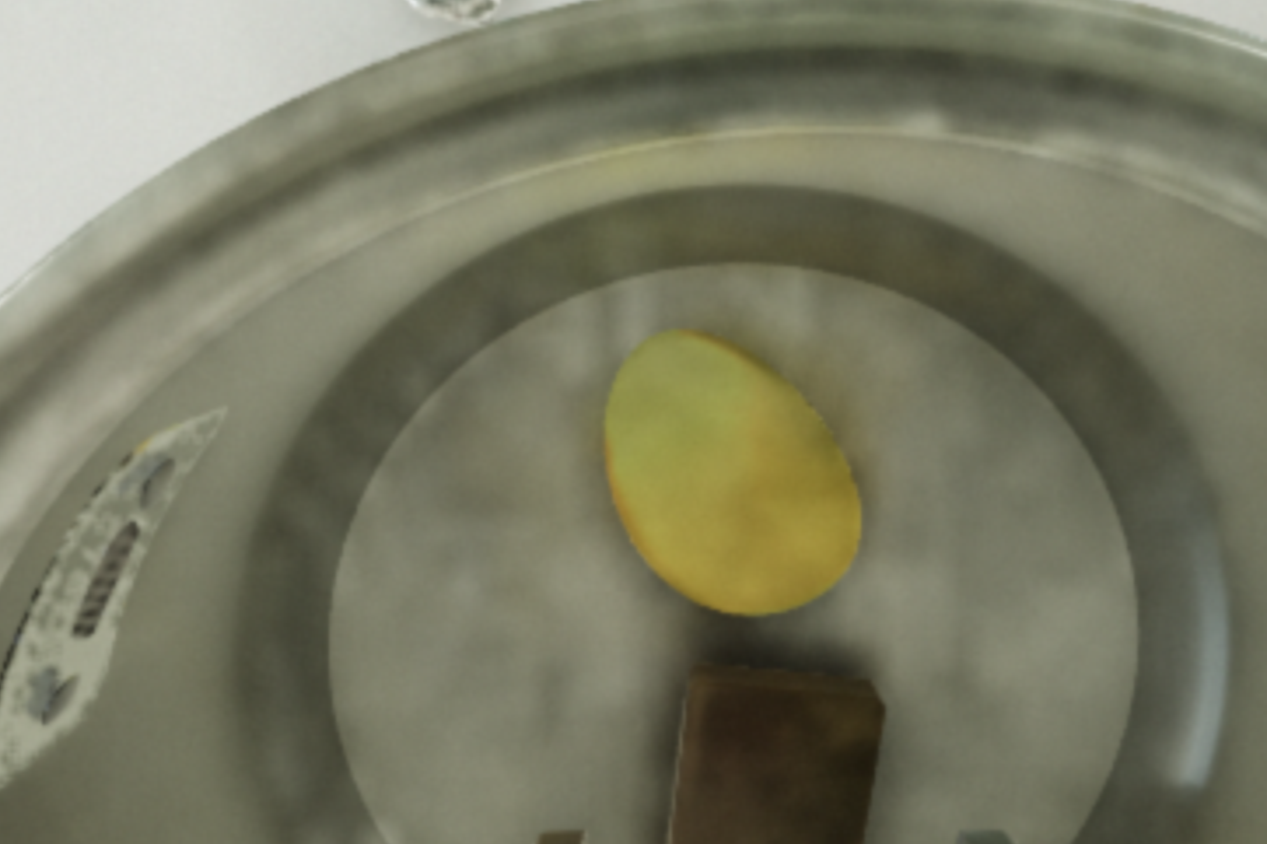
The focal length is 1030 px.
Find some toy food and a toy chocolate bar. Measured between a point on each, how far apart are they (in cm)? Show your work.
Toy food: at (698, 432), depth: about 15.7 cm
Toy chocolate bar: at (764, 817), depth: about 17.1 cm
Gap across the image: about 6.4 cm
Depth gap = 17.1 - 15.7 = 1.4 cm
Total distance = sqrt(gap across the image^2 + depth gap^2) = sqrt(6.4^2 + 1.4^2) = 6.6 cm
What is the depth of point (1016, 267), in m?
0.15
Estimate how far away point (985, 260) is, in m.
0.15
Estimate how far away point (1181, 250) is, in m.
0.10
